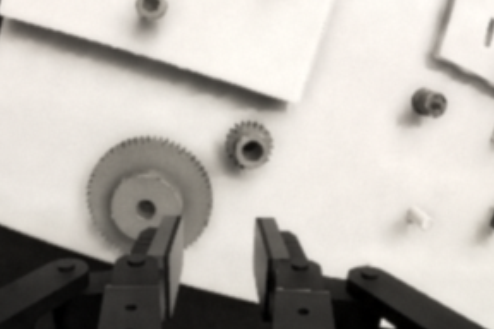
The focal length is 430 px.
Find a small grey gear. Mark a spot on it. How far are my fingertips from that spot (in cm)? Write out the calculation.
Where the fingertips would meet: pixel (218, 248), depth ~ 15.0 cm
Small grey gear: pixel (240, 137), depth ~ 19.2 cm
Ahead = object depth - fingertip depth = 19.2 - 15.0 = 4.2 cm
Right of the fingertips ~ 0.9 cm
Down from the fingertips ~ -4.0 cm
Total distance = sqrt(ahead**2 + right**2 + down**2) = sqrt(4.2**2 + 0.9**2 + (-4.0)**2) = 5.9 cm
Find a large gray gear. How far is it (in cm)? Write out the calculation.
Pixel: (138, 170)
Edges: (89, 197), (212, 189)
Size in pixels = sqrt((212 - 89)**2 + (197 - 189)**2) = 123 px
Physical size ~ 6.1 cm
Depth = focal length * physical size / size in pixels = 430 * 6.1 / 123 = 21.3 cm
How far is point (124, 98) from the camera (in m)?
0.20
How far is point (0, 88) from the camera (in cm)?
19.8
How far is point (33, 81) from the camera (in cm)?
19.8
